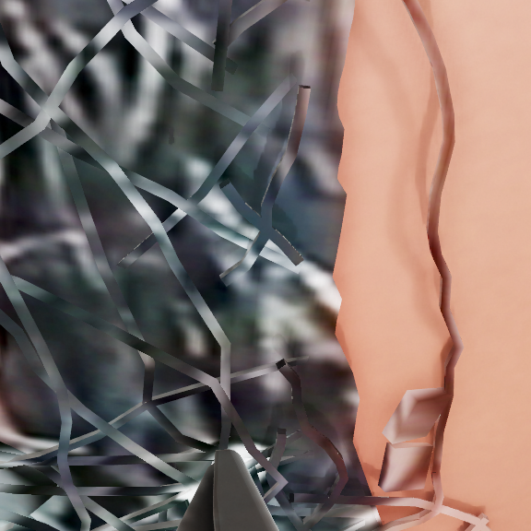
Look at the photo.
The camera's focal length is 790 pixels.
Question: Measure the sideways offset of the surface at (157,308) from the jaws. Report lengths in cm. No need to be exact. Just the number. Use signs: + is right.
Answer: -1

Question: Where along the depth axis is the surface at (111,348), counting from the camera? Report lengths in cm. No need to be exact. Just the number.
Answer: 11

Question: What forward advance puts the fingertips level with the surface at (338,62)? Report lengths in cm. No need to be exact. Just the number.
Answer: 1

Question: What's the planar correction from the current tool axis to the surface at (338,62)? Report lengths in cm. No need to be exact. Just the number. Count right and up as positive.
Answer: (1, 6)

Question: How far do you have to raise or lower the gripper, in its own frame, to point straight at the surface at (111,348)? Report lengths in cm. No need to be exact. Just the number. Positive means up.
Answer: 2

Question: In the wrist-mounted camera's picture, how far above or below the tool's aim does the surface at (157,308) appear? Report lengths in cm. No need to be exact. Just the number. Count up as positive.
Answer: 3

